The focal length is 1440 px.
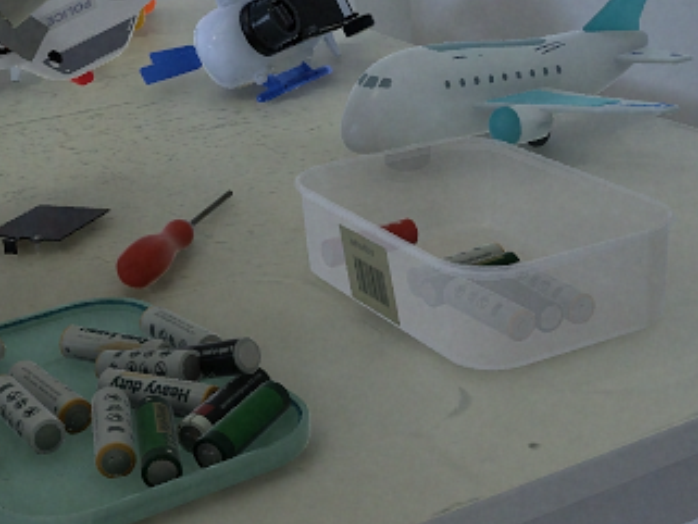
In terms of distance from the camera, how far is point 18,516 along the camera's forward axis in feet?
1.555

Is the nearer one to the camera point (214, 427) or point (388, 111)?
point (214, 427)

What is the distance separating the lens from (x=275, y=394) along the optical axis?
535 millimetres

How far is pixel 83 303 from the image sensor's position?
0.649m

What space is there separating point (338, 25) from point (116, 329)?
50.1 centimetres

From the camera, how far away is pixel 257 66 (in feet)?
3.326

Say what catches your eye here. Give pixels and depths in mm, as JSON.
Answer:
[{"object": "black battery cover", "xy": [35, 222], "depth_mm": 771}, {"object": "clear plastic tub", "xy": [509, 314], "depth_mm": 564}, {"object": "green battery", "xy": [246, 416], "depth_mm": 518}]

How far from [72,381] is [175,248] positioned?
137mm

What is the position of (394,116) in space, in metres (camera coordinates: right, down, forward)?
(0.026, -0.082, 0.806)

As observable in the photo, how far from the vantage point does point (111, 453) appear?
1.650 feet

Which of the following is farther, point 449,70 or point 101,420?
point 449,70

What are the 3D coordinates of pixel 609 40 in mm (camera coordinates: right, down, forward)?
(160, -136, 880)

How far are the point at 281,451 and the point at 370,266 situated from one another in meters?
0.127

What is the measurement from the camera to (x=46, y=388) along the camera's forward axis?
0.550 metres

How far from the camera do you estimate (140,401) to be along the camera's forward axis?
535 millimetres

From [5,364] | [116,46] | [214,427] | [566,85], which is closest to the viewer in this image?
[214,427]

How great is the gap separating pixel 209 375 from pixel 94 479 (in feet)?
0.225

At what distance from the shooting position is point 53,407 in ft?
1.773
